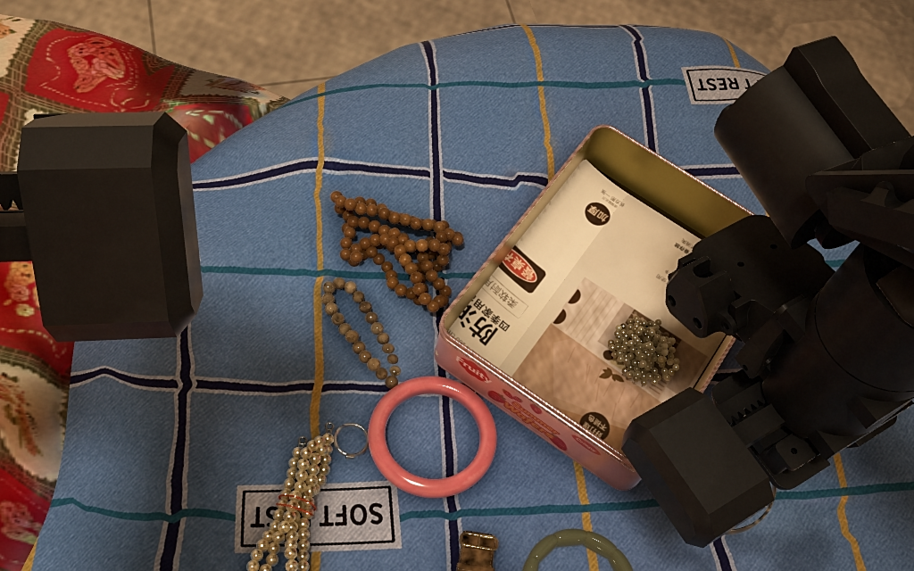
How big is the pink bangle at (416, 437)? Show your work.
True size: about 7.9 cm
Edge pixels: (367, 437), (497, 437)
Size in the image = 497 - 367 = 130 px
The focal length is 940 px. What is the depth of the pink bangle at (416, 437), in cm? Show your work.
Distance from the camera = focal length * true size / size in the image = 940 * 7.9 / 130 = 57.1 cm
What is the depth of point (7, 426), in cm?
55.4
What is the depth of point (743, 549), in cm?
56.8
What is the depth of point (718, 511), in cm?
40.3
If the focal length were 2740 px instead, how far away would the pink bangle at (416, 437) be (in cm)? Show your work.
Distance from the camera = focal length * true size / size in the image = 2740 * 7.9 / 130 = 166.5 cm
